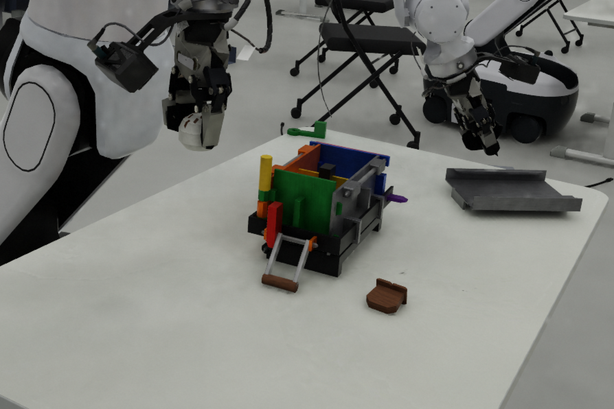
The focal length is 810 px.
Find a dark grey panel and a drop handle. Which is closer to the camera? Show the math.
Dark grey panel: at (488, 181), depth ≈ 135.2 cm
Drop handle: at (290, 283), depth ≈ 97.7 cm
Depths: 97.7 < 135.2
Answer: drop handle
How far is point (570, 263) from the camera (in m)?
1.112
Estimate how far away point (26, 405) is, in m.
0.744
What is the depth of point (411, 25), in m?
1.262
